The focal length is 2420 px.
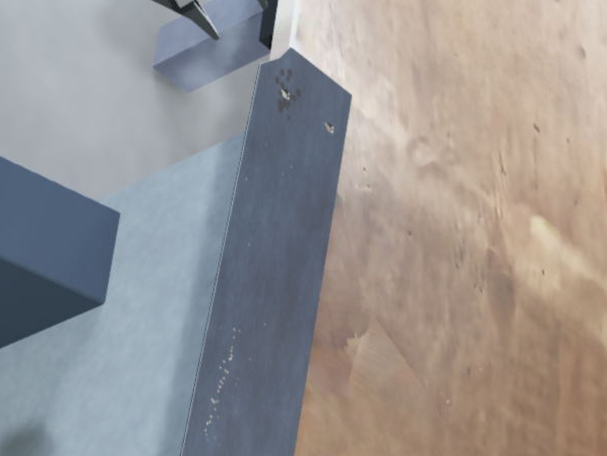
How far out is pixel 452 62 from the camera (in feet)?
5.755

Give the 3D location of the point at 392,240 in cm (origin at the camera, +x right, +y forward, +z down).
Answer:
(6.0, 162.7, 0.9)

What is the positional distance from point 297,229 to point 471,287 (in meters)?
0.184

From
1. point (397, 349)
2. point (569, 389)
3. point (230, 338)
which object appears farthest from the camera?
point (569, 389)

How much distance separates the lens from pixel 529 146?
1.797m

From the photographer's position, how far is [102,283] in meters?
2.376

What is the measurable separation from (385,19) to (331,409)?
323 mm

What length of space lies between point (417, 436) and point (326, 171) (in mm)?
183

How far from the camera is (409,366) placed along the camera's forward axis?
5.234ft

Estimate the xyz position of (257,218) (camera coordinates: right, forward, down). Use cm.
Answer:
(-2.9, 152.0, -0.6)

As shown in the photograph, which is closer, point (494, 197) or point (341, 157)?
point (341, 157)

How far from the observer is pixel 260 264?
59.37 inches

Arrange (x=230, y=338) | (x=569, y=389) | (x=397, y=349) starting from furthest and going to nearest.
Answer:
(x=569, y=389) → (x=397, y=349) → (x=230, y=338)

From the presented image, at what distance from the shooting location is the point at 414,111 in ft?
5.565

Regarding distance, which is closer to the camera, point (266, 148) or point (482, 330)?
point (266, 148)

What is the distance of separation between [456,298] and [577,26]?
34.0cm

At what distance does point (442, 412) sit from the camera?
1607 millimetres

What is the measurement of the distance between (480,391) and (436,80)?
233 millimetres

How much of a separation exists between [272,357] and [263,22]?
298 millimetres

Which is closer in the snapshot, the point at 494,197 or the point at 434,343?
the point at 434,343

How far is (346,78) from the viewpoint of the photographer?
1.646 m

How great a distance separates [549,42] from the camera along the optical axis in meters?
1.868

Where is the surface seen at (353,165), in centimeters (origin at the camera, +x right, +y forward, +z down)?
(3.3, 162.0, -4.2)
